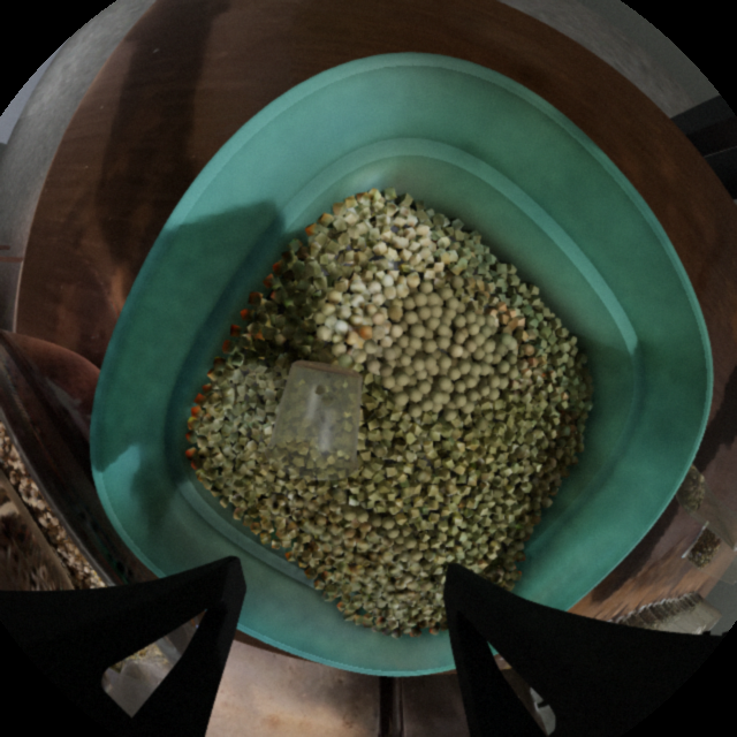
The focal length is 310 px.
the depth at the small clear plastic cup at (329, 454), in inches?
The small clear plastic cup at (329, 454) has a depth from the camera of 4.8 inches.
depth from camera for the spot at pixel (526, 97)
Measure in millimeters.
The depth of the spot at pixel (526, 97) is 63 millimeters.
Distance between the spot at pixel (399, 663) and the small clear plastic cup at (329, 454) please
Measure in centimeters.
A string stretched from the spot at pixel (399, 663) to the small clear plastic cup at (329, 454) would measure 14.6 centimeters.
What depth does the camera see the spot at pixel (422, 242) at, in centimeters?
From the lens, the spot at pixel (422, 242) is about 15.1 centimeters away.
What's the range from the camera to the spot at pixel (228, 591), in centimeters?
Looking through the camera, the spot at pixel (228, 591) is about 6.3 centimeters away.
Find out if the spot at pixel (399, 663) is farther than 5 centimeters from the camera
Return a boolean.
true
